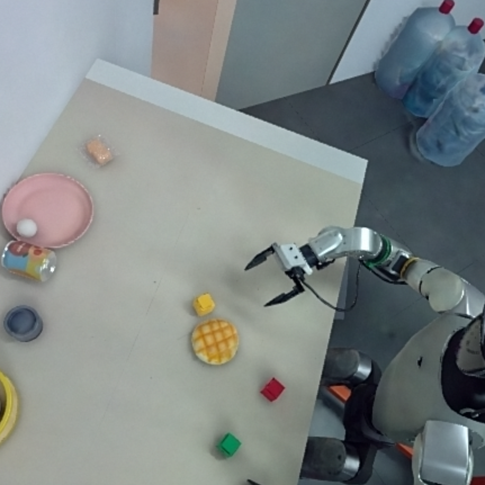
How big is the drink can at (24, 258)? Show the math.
Actual span ≈ 10.3 cm
Opposite edges: (3, 252), (53, 268)
Span in the image = √((53 − 3)² + (268 − 252)²) = 52 px
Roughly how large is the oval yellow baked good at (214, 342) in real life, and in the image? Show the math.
Actual span ≈ 9.7 cm
Opposite edges: (214, 318), (214, 364)
Span in the image = 364 − 318 = 46 px
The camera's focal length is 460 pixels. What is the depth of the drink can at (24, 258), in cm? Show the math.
Distance = focal length × actual span / span in the image = 460 × 10.3 / 52 = 91.1 cm
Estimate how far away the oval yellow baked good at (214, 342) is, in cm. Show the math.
Distance = focal length × actual span / span in the image = 460 × 9.7 / 46 = 97.0 cm
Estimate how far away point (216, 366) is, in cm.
96.5
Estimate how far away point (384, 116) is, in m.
2.494
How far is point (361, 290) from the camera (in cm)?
203.2
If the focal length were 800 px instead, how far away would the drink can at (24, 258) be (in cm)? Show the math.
Distance = focal length × actual span / span in the image = 800 × 10.3 / 52 = 158.5 cm
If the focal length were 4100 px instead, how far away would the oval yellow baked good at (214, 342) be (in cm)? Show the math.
Distance = focal length × actual span / span in the image = 4100 × 9.7 / 46 = 864.6 cm
